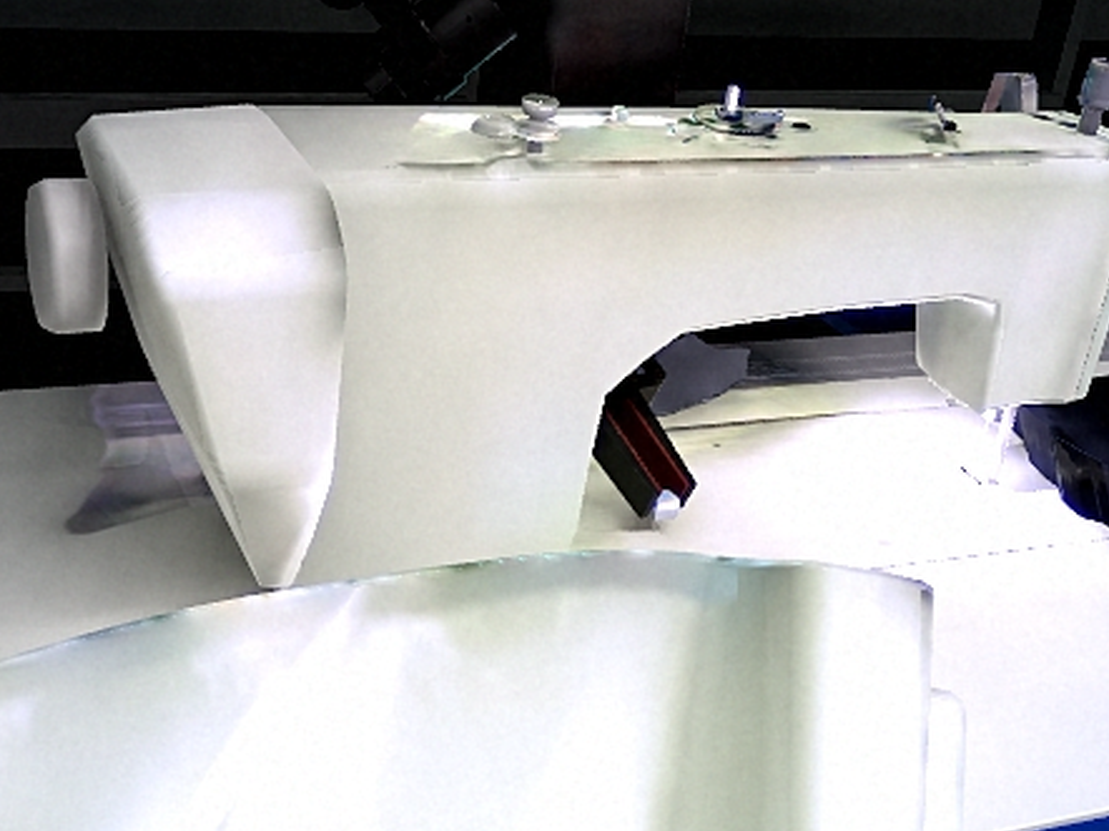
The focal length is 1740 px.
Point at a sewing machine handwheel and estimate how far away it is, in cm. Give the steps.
Location: (56, 242)
Endpoints: (66, 178), (66, 333)
Span in the image = 333 - 178 = 155 px
True span ≈ 7.1 cm
Depth = focal length * true span / span in the image = 1740 * 7.1 / 155 = 79.7 cm
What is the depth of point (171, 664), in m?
0.46
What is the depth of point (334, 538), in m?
0.90
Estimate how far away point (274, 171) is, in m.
0.79
